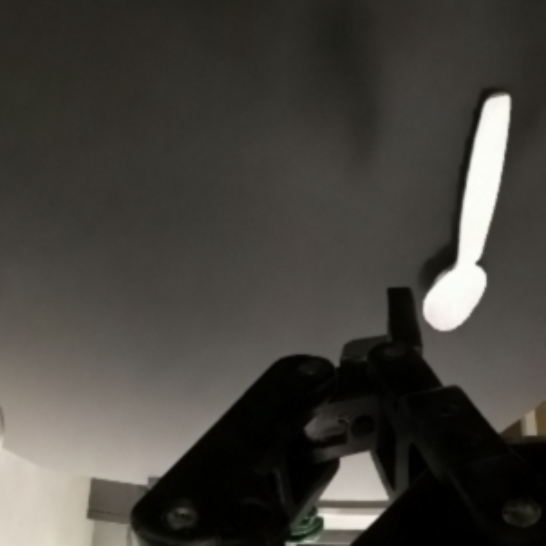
(1) Range to the white utensil seen at (461, 297)? Answer in a sentence.
Solution: The camera is separated from the white utensil seen at (461, 297) by 27 centimetres.
(2) In terms of distance from the camera, by what margin does pixel (22, 295) exceed pixel (156, 31)? Answer in a sentence.
Solution: Pixel (22, 295) is farther from the camera than pixel (156, 31) by 17 centimetres.
(3) Which one is less deep in the scene, pixel (436, 51) or pixel (259, 423)? Answer in a sentence.
Solution: Depth-wise, of pixel (436, 51) and pixel (259, 423), the nearer is pixel (259, 423).
(4) Estimate how far from the lens pixel (169, 508) is. Answer in a sentence.
Solution: From the lens, pixel (169, 508) is about 8 centimetres away.
(5) Need depth of pixel (18, 33) from the camera. Answer in a sentence.
Solution: The distance between the camera and pixel (18, 33) comes out to 16 centimetres.
(6) Can you tell how far pixel (176, 75) is from the camera? Answer in a sentence.
Solution: From the lens, pixel (176, 75) is about 17 centimetres away.
(7) Calculate the distance from pixel (436, 51) to the white utensil seen at (461, 297). Answer in a sentence.
Solution: The real-world distance between pixel (436, 51) and the white utensil seen at (461, 297) is approximately 15 centimetres.
(8) How much is the distance from pixel (169, 508) to pixel (156, 31)? Answer in a sentence.
Solution: Between pixel (169, 508) and pixel (156, 31), the distance is 12 centimetres.
